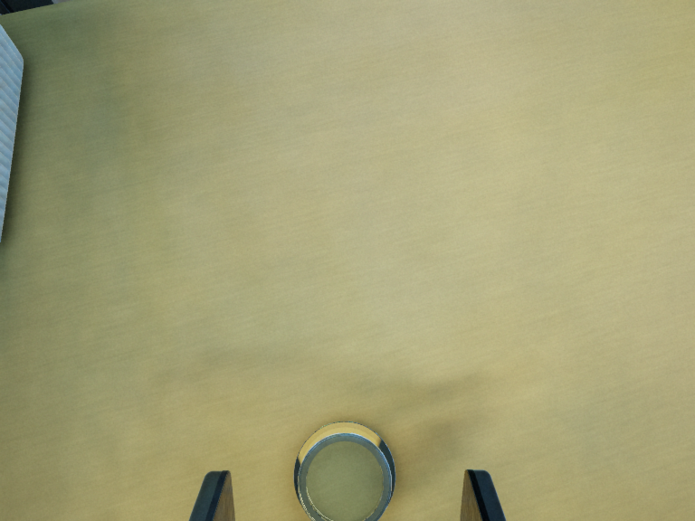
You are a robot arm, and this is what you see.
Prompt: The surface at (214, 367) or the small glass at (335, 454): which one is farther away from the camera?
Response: surface at (214, 367)

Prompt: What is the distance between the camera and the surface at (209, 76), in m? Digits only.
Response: 0.318

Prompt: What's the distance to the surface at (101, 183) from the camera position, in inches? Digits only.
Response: 11.6

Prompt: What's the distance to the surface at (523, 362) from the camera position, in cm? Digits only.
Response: 26.2

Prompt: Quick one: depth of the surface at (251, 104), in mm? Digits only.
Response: 312

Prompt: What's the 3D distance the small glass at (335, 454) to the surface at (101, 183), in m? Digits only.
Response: 0.206

